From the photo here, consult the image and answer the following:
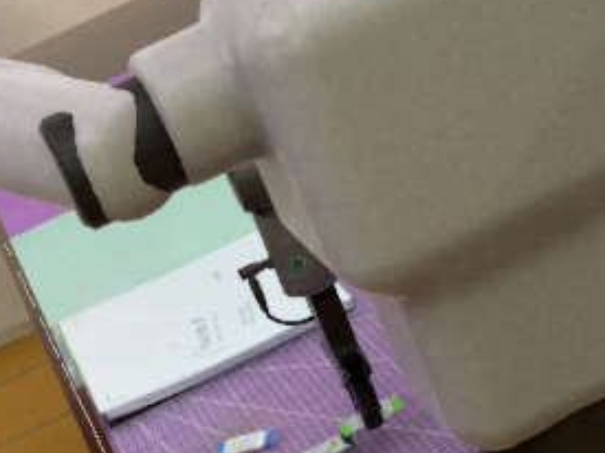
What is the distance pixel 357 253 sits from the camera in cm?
108.1

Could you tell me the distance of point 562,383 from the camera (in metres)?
1.172

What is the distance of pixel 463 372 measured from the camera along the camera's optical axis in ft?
3.783

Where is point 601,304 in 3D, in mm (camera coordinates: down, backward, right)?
(55, -1164, 210)

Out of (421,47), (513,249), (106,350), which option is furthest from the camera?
(106,350)

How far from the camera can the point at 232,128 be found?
108.5cm

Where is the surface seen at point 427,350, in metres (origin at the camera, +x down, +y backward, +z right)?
(0.087, -1.158, 0.088)

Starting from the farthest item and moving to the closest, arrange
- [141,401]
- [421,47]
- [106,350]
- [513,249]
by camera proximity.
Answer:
[106,350], [141,401], [513,249], [421,47]

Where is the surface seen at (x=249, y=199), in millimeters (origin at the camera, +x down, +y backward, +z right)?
(-24, -1409, -45)

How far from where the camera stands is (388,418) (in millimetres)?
1569

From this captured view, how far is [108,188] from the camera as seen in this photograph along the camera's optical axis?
1.076 m

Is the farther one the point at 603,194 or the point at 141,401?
the point at 141,401

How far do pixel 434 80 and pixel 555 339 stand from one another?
0.224 meters

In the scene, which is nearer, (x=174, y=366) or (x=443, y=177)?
(x=443, y=177)

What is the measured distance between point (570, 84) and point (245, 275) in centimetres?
45.6

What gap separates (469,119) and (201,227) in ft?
3.779

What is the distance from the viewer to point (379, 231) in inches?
42.19

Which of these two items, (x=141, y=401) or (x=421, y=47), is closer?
(x=421, y=47)

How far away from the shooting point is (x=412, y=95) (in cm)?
105.0

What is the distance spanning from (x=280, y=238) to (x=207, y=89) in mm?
372

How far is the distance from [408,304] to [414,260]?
0.063 metres

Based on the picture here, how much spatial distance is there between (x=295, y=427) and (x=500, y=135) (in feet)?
2.016

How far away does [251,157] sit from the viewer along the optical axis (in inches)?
43.90
